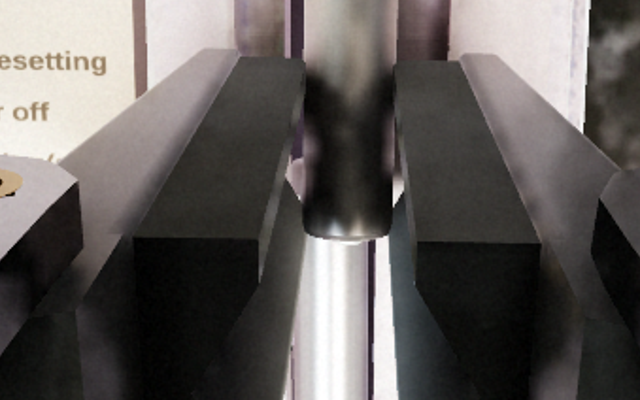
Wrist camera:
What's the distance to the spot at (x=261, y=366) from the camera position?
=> ~7.5 cm.
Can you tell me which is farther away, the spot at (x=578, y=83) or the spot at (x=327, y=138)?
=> The spot at (x=578, y=83).
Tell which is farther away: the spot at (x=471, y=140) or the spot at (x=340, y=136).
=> The spot at (x=340, y=136).
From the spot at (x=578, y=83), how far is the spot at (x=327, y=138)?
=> ~4.0 cm.
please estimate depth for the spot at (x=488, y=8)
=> ~11.6 cm.
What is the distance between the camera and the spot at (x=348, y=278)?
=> ~12.6 cm.
